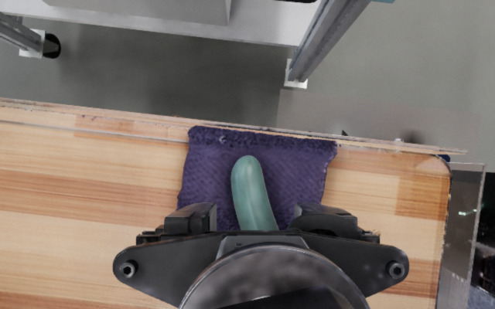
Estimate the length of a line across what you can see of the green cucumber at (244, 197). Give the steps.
Physical size ≈ 2.2 cm
Opposite edges: (233, 201), (266, 191)
Size in the image = √((266 − 233)² + (201 − 191)²) = 34 px
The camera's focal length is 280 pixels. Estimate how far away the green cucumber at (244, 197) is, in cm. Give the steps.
Distance from the camera = focal length × physical size / size in the image = 280 × 2.2 / 34 = 18.1 cm
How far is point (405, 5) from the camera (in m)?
0.74
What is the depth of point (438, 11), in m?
0.74
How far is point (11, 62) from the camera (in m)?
0.72
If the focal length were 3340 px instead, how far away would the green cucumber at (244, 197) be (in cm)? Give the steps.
Distance from the camera = focal length × physical size / size in the image = 3340 × 2.2 / 34 = 216.1 cm
